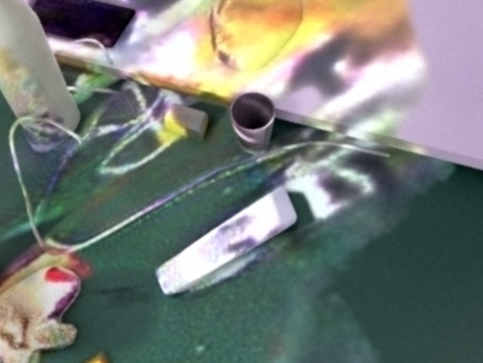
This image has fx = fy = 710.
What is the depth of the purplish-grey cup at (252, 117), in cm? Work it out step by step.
True span ≈ 8.5 cm
Endpoints: (252, 92), (252, 152)
Apparent span = 152 - 92 = 60 px
Distance from the camera = focal length · true span / apparent span = 710 · 8.5 / 60 = 100.6 cm
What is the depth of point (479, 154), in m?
0.928
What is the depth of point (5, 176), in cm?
97.2
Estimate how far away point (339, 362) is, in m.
0.846
